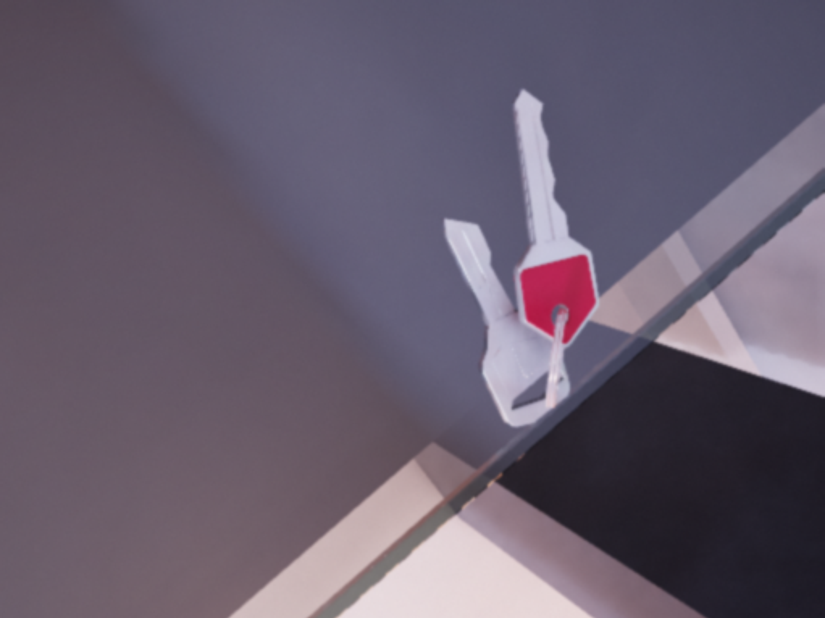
Horizontally, the point at (525, 260) is offset from the gripper to the right.
Distance from the fingertips to the keys: 5.9 in.
With the gripper as reference, the point at (554, 336) sits to the right.
Only counting the approach direction, the point at (554, 336) is forward of the fingertip plane by 5.1 in.
Right now, the point at (549, 320) is 5.8 in from the gripper tips.
